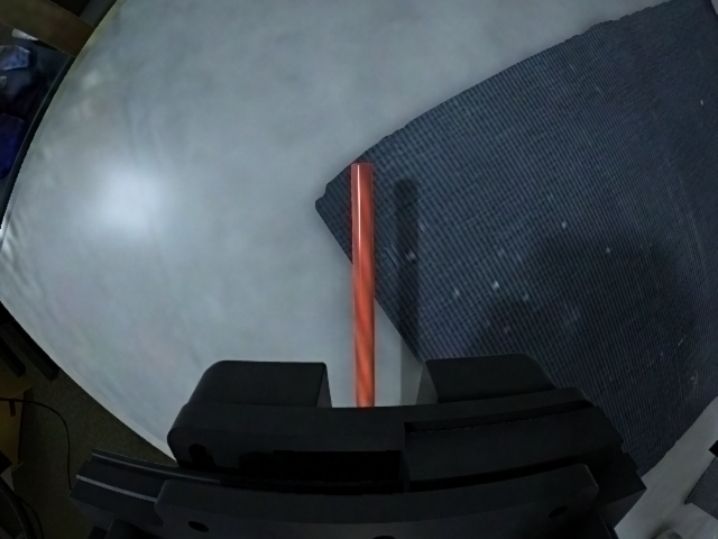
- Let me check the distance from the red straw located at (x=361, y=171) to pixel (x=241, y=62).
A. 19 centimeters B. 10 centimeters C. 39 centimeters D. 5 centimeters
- B
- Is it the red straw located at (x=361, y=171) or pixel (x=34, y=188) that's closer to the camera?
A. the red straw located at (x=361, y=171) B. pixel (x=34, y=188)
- A
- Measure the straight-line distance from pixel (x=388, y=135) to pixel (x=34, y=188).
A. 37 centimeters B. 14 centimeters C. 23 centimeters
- C
